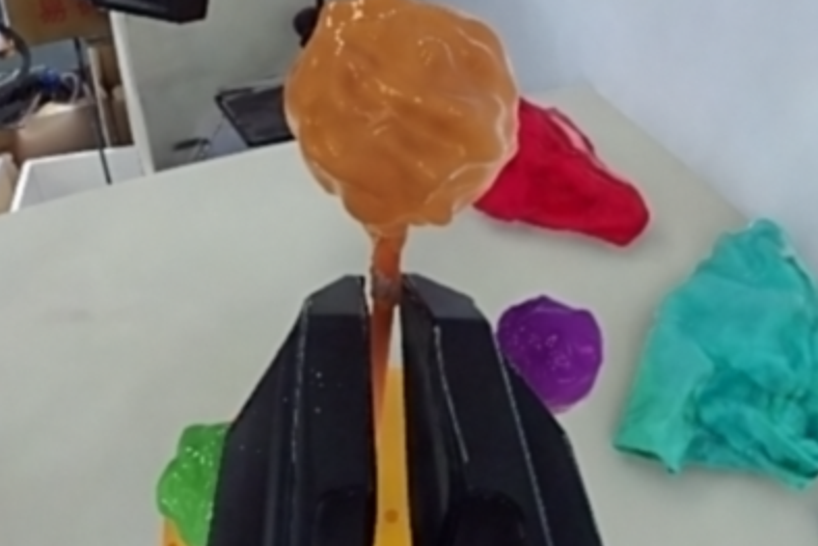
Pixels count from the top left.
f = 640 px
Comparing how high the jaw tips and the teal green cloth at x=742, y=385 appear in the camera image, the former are higher.
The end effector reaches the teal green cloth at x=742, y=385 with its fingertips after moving 27 cm right, 23 cm down and 20 cm forward.
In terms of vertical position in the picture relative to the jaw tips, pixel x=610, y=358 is further down.
